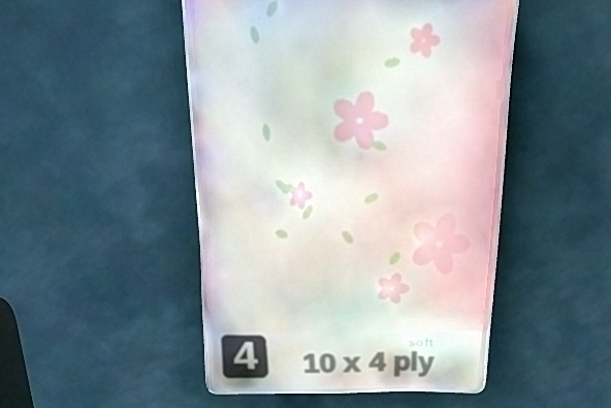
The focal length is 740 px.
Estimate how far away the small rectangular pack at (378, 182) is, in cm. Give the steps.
Physical size ≈ 5.1 cm
Edge pixels: (195, 182), (502, 182)
Size in the image = 502 - 195 = 307 px
Depth = focal length · physical size / size in the image = 740 · 5.1 / 307 = 12.3 cm
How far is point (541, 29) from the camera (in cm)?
13.9
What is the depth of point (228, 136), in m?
0.119
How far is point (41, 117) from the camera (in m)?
0.142
